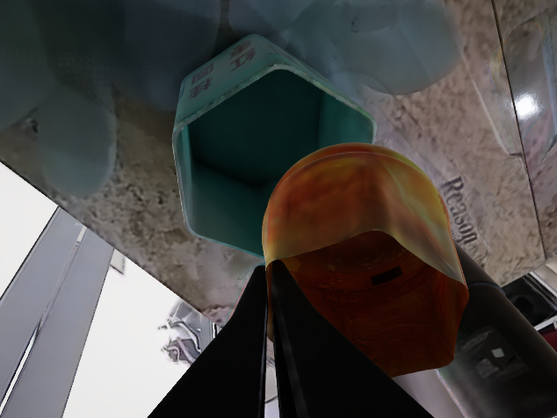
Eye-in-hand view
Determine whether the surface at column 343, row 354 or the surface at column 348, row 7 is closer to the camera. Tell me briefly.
The surface at column 343, row 354.
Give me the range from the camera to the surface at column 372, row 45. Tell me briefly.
Close to 236 millimeters.
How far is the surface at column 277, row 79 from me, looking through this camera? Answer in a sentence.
That's 232 millimeters.
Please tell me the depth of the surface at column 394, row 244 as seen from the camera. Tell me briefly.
Close to 155 millimeters.
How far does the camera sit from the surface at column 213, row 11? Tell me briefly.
209 millimeters.
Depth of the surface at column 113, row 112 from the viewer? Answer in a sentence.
The surface at column 113, row 112 sits about 229 millimeters away.
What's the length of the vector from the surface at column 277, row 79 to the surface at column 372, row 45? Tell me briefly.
Just about 69 millimeters.
